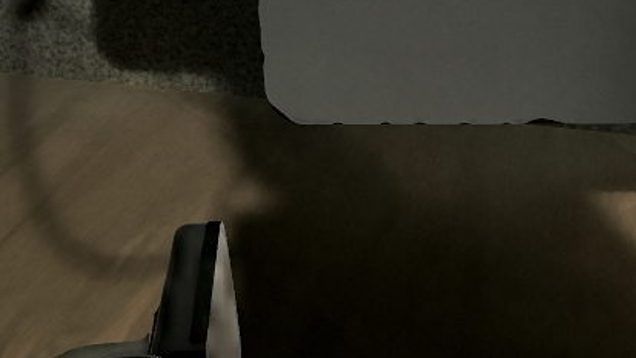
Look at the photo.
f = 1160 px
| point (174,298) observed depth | 13.2 centimetres |
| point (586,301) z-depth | 89.7 centimetres |
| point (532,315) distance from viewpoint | 86.9 centimetres |
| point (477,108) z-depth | 35.9 centimetres |
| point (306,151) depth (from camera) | 121.0 centimetres |
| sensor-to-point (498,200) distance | 110.0 centimetres |
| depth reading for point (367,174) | 115.2 centimetres |
